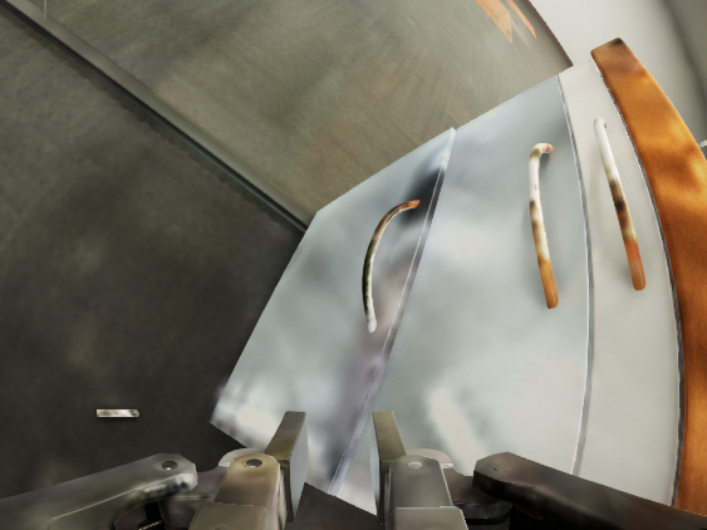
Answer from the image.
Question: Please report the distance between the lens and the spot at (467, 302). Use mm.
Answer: 212

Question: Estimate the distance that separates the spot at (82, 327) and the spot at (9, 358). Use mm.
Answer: 123

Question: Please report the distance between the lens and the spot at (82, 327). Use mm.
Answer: 367

